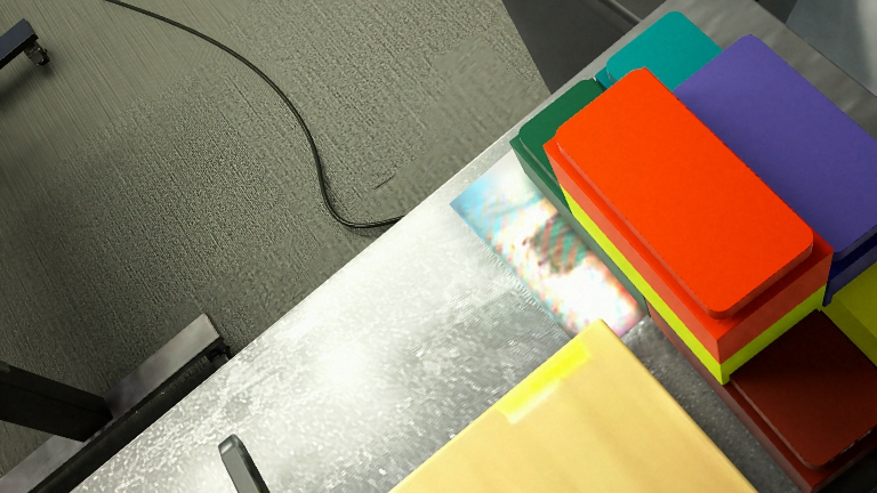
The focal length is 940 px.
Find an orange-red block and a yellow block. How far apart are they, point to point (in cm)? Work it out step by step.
Orange-red block: at (708, 200), depth ≈ 61.7 cm
Yellow block: at (724, 370), depth ≈ 68.0 cm
Gap in the image plane ≈ 12.3 cm
Depth gap = 68.0 − 61.7 = 6.3 cm
Total distance = √(gap in the image plane² + depth gap²) = √(12.3² + 6.3²) = 13.8 cm
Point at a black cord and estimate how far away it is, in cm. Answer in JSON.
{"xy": [121, 3], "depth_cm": 237.7}
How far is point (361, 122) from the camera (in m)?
2.042
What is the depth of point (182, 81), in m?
2.238
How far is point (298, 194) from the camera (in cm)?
202.4
